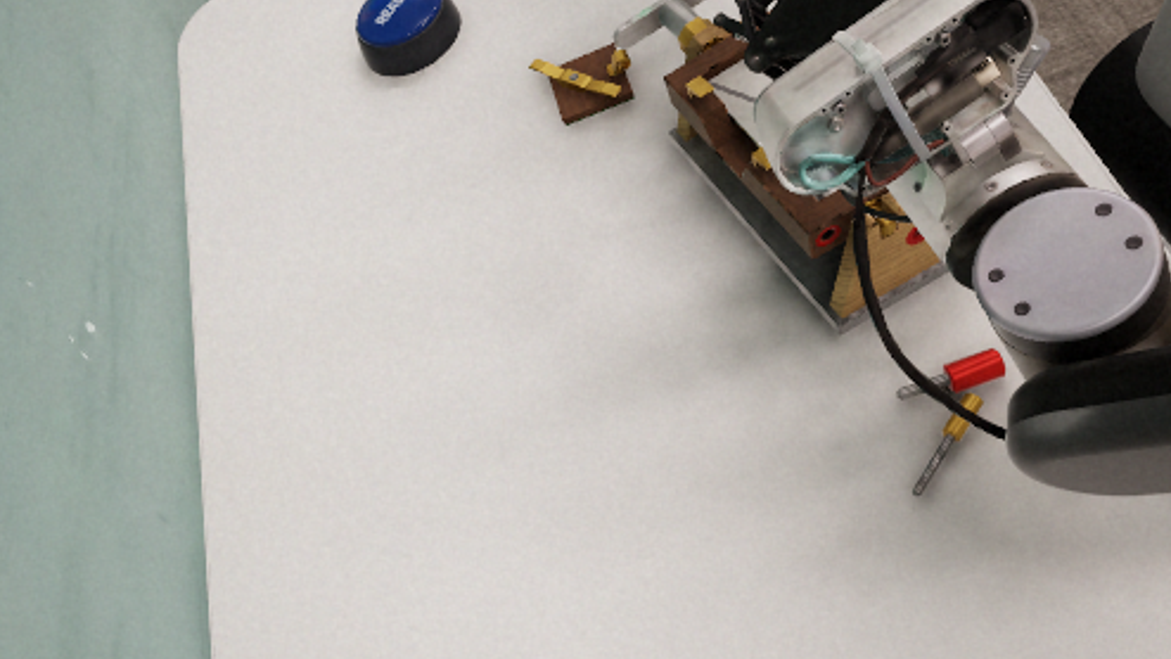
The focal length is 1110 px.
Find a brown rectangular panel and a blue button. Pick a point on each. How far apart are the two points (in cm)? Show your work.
Brown rectangular panel: at (584, 84), depth: about 80.9 cm
Blue button: at (423, 29), depth: about 88.6 cm
Difference in the image plane: about 13.4 cm
Depth difference = 88.6 - 80.9 = 7.7 cm
Distance = sqrt(difference in the image plane^2 + depth difference^2) = sqrt(13.4^2 + 7.7^2) = 15.5 cm
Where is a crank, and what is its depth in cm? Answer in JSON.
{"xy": [660, 13], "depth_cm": 73.5}
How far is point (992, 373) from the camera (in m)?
0.594
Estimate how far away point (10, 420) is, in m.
0.600
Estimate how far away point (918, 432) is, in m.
0.607
